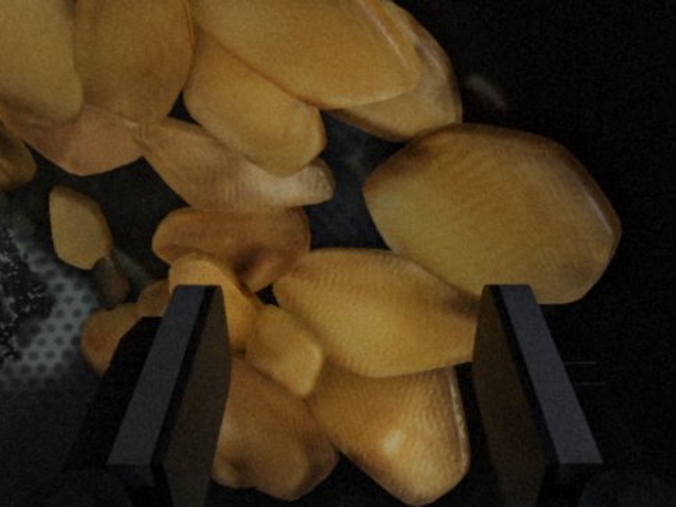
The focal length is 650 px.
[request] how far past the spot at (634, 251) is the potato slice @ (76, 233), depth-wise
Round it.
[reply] Approximately 0.09 metres.
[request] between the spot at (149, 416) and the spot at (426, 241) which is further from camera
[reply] The spot at (426, 241).
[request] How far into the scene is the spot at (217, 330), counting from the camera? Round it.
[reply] Approximately 0.10 metres.
